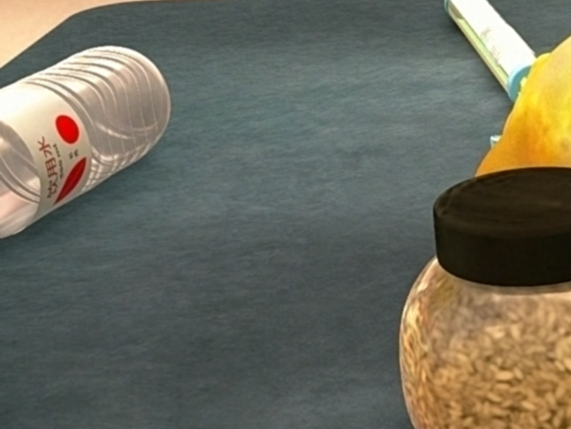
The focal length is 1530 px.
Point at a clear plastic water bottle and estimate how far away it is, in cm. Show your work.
Position in the image: (67, 107)
Edges: (32, 74), (97, 183)
Apparent size = sqrt((97 - 32)^2 + (183 - 74)^2) = 127 px
Real size: about 6.7 cm
Depth = focal length * real size / apparent size = 1530 * 6.7 / 127 = 80.7 cm
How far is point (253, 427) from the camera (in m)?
0.58
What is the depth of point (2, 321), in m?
0.69
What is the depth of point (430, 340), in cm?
50.2
